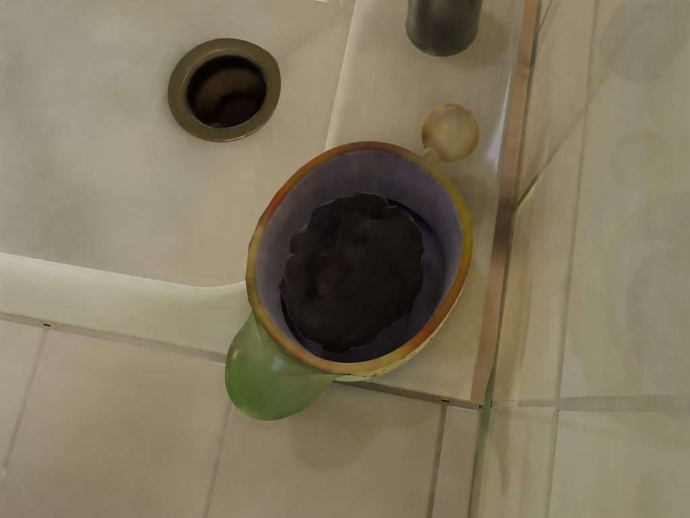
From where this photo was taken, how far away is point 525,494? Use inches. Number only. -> 8.1
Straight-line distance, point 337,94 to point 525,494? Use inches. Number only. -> 9.7
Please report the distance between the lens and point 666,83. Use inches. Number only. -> 5.6
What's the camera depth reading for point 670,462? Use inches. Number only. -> 4.3
